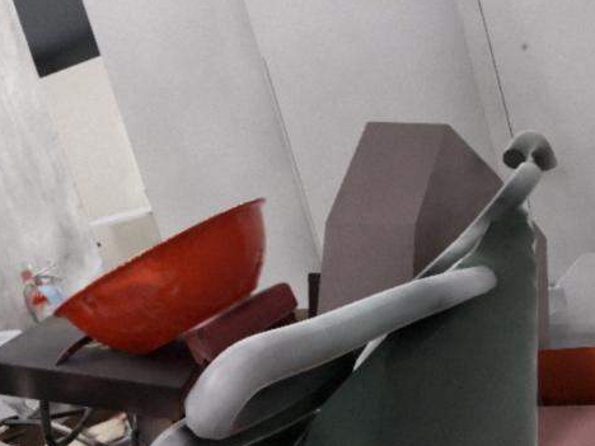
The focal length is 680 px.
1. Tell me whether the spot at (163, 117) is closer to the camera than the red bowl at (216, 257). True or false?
false
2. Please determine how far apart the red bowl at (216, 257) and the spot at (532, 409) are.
203 mm
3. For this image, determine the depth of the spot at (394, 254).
342 mm
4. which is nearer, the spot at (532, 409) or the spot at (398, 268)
the spot at (532, 409)
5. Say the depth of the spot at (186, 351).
483 mm
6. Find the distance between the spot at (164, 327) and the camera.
413 mm
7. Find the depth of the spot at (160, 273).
396 mm
